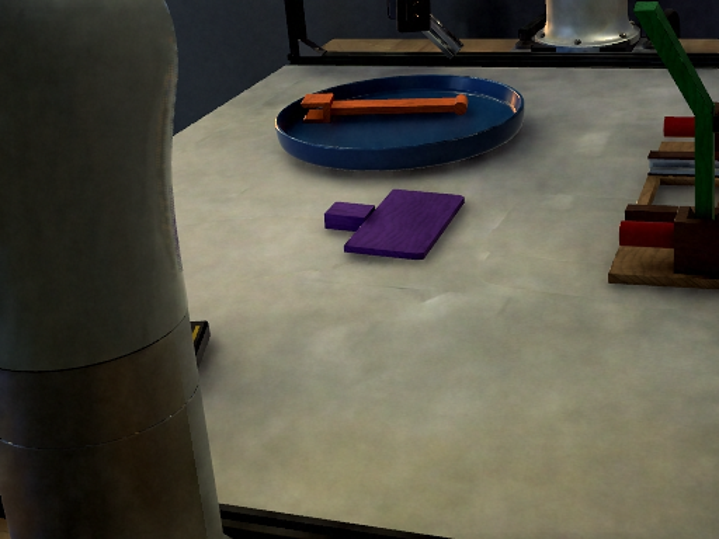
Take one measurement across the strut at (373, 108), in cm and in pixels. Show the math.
Actual size ≈ 14.9 cm
Opposite edges: (322, 108), (467, 108)
Apparent size = 467 − 322 = 145 px
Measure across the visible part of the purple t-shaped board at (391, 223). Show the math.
Actual size ≈ 10.4 cm
Opposite edges: (324, 217), (446, 228)
Apparent size = √((446 − 324)² + (228 − 217)²) = 122 px
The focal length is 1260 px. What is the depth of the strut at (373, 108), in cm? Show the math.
Distance = focal length × actual size / apparent size = 1260 × 14.9 / 145 = 129.5 cm
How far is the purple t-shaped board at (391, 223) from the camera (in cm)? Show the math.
Distance = focal length × actual size / apparent size = 1260 × 10.4 / 122 = 107.4 cm
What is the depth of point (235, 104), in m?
1.452
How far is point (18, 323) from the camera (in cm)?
49.9
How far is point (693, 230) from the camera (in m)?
0.886
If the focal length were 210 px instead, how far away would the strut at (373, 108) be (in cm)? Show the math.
Distance = focal length × actual size / apparent size = 210 × 14.9 / 145 = 21.6 cm
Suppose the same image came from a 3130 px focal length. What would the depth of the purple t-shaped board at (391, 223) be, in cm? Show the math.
Distance = focal length × actual size / apparent size = 3130 × 10.4 / 122 = 266.8 cm
